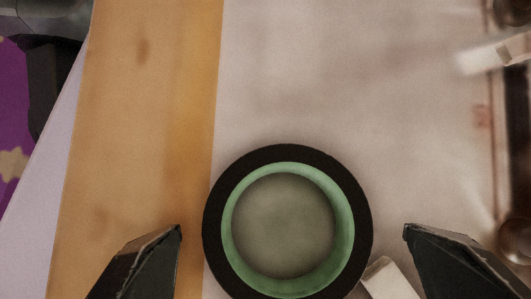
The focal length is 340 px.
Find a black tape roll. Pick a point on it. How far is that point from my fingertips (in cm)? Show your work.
Where the fingertips would meet: at (292, 232), depth: about 10.6 cm
Black tape roll: at (358, 214), depth: about 10.5 cm
Forward = object depth - fingertip depth = 10.5 - 10.6 = -0.1 cm
Right of the fingertips: about 2.0 cm
Down from the fingertips: about -0.6 cm
Distance = sqrt(forward^2 + right^2 + down^2) = sqrt((-0.1)^2 + 2.0^2 + (-0.6)^2) = 2.1 cm
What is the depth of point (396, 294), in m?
0.111
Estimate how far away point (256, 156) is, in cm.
10.8
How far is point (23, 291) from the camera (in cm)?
13.7
